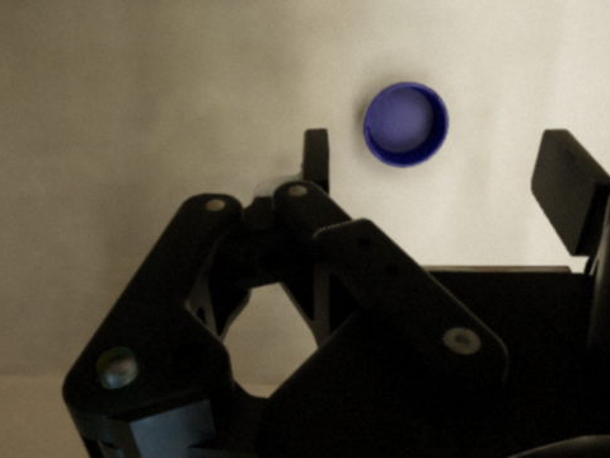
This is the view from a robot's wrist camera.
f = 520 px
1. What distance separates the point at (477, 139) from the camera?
198 mm
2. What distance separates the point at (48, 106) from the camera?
200 mm
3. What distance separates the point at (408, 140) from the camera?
197 mm
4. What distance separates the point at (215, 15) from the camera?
188 mm
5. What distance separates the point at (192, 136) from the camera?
202 mm
